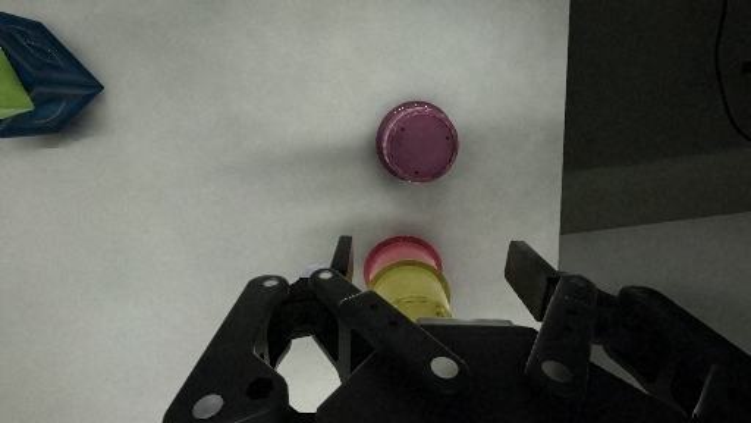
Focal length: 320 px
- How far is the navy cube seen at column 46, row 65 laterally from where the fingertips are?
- Close to 23.3 centimetres left.
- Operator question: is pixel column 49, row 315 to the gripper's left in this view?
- yes
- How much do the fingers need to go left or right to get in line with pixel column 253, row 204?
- About 12.8 centimetres left, I think.
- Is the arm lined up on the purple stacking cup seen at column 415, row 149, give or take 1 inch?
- no
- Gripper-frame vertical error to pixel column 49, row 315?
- The gripper's vertical error to pixel column 49, row 315, expressed in its own frame, is 10.9 centimetres down.
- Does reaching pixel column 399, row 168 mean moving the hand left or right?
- Left!
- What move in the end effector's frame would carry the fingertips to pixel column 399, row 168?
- It's 1.2 centimetres left, 3.3 centimetres up and 5.0 centimetres forward in the gripper's frame.
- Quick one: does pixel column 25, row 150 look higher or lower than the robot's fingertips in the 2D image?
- In the 2D image, pixel column 25, row 150 appears higher than the robot's fingertips.
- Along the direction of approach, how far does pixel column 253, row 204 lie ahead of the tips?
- Something like 9.2 centimetres.
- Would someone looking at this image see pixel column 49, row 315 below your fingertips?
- Yes.
